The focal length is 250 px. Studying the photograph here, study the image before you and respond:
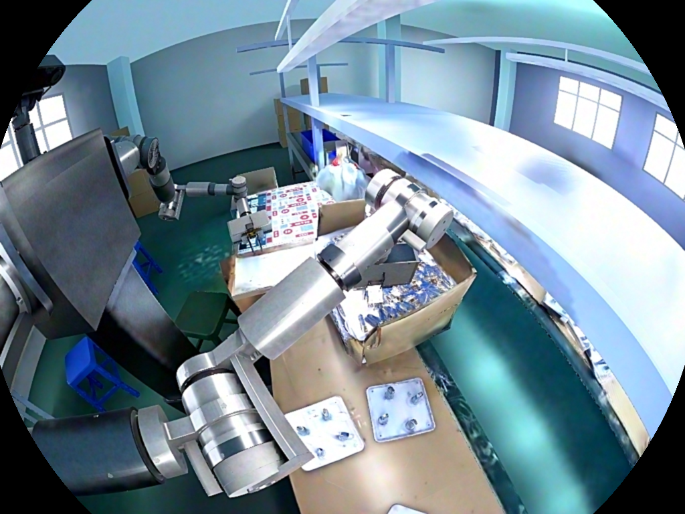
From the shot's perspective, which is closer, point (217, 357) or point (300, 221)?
point (217, 357)

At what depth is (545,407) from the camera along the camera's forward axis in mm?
432

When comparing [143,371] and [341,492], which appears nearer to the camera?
[341,492]

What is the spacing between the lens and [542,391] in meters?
0.472

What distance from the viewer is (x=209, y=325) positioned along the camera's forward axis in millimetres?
1061

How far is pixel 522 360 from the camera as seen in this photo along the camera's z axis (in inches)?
22.15

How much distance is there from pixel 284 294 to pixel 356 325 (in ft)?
1.108

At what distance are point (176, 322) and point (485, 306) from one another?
140.5cm

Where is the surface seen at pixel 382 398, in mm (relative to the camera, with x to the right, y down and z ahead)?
(96, 340, 523)

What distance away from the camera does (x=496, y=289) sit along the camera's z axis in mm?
786

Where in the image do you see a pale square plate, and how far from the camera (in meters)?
(398,413), 0.488 meters

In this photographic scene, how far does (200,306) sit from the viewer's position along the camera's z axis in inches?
45.32

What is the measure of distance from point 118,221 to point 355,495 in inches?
28.98

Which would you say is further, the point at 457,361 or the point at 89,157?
the point at 457,361

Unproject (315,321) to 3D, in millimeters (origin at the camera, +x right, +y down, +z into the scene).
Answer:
(-27, 65, 242)

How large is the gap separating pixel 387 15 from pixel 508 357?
823mm

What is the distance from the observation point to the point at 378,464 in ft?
1.330

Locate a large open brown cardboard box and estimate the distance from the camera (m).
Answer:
[395, 332], 0.506 m

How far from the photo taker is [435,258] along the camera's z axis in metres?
0.689

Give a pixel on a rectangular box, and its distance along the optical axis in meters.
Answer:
[240,255], 0.936 meters
